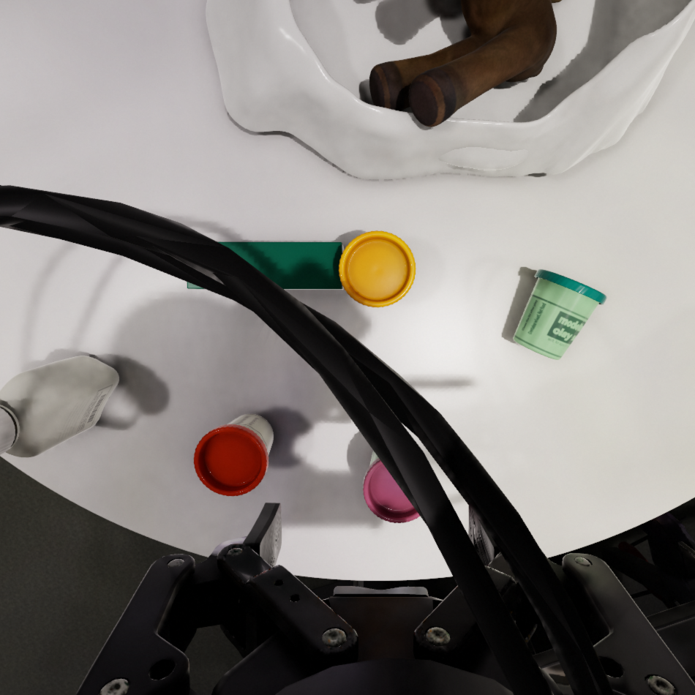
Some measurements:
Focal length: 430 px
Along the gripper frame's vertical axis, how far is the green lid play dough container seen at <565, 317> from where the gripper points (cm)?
9.0 centimetres up.
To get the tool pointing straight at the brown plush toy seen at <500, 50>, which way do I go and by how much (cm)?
7.7 centimetres right, 24.9 centimetres up.
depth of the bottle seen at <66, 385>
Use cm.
28.4 centimetres.
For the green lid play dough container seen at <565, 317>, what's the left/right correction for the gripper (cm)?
13.6 centimetres right.
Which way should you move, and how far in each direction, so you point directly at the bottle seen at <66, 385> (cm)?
20.3 centimetres left, 4.5 centimetres up.
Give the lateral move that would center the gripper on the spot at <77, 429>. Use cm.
21.9 centimetres left.
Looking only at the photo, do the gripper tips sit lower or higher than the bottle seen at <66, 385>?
Lower.
